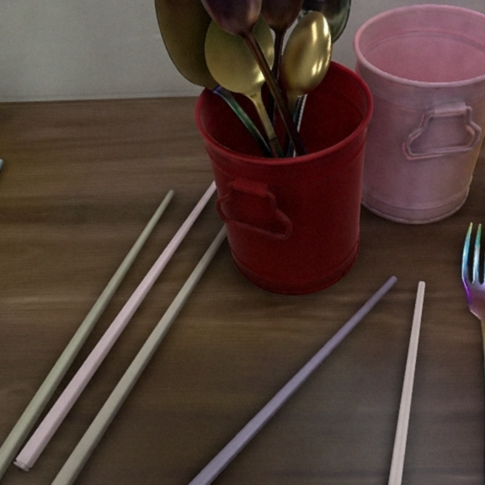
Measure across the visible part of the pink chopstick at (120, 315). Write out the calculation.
True size ≈ 17.8 cm
Opposite edges: (20, 468), (188, 215)
Size in pixels = sqrt((188 - 20)^2 + (468 - 215)^2) = 304 px
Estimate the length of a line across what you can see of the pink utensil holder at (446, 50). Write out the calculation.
True size ≈ 14.0 cm
Opposite edges: (378, 215), (447, 5)
Size in pixels = sqrt((447 - 378)^2 + (215 - 5)^2) = 221 px
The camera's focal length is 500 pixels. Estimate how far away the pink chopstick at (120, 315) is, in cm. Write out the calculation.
Distance = focal length * true size / size in pixels = 500 * 17.8 / 304 = 29.3 cm
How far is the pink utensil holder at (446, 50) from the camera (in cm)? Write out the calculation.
Distance = focal length * true size / size in pixels = 500 * 14.0 / 221 = 31.7 cm
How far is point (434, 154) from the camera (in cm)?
29.3
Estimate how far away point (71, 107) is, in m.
0.45
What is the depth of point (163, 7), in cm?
23.6
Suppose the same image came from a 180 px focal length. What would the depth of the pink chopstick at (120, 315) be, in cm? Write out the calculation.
Distance = focal length * true size / size in pixels = 180 * 17.8 / 304 = 10.5 cm
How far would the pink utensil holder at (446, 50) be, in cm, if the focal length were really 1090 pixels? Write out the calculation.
Distance = focal length * true size / size in pixels = 1090 * 14.0 / 221 = 69.0 cm
